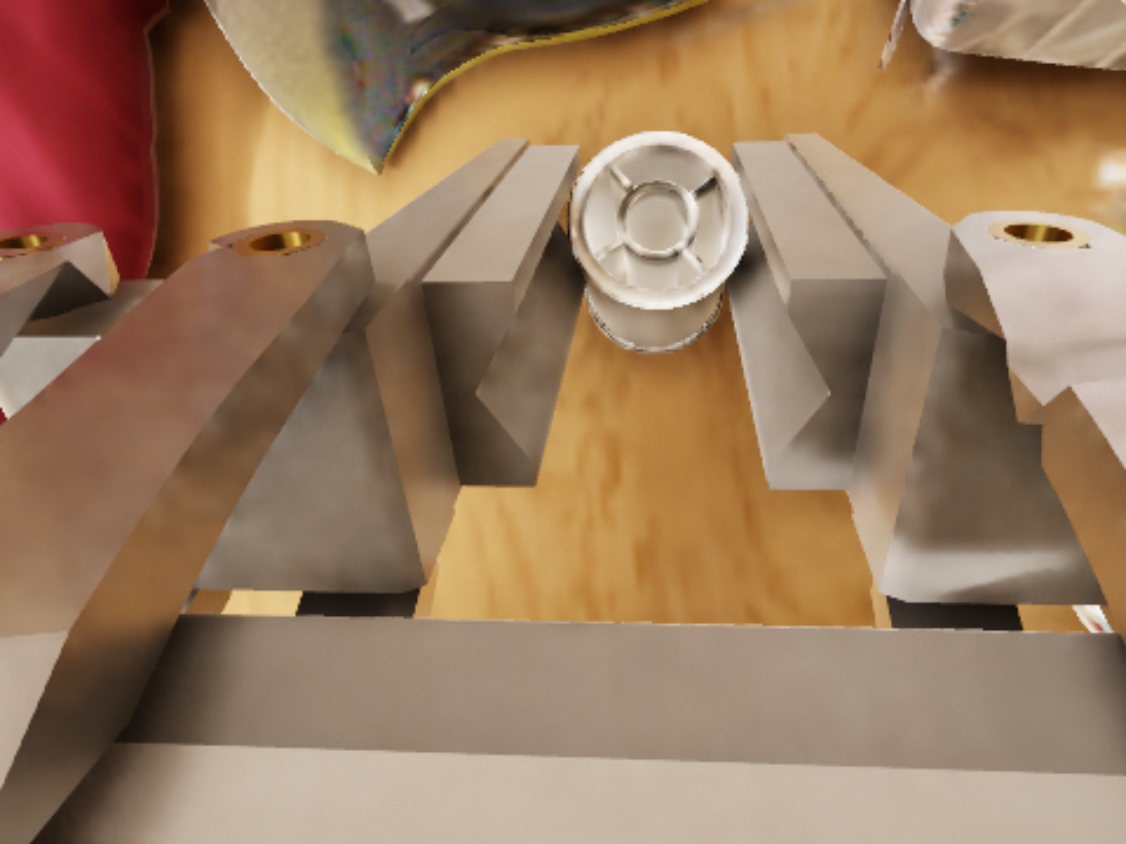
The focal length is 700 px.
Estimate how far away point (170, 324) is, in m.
0.036
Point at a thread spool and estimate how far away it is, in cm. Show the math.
Pixel: (690, 214)
Edge pixels: (578, 264), (748, 216)
Size in the image = √((748 − 578)² + (264 − 216)²) = 177 px
Real size ≈ 2.3 cm
Depth = focal length × real size ÷ size in the image = 700 × 2.3 ÷ 177 = 9.1 cm
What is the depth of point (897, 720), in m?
0.021
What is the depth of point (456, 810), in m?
0.019
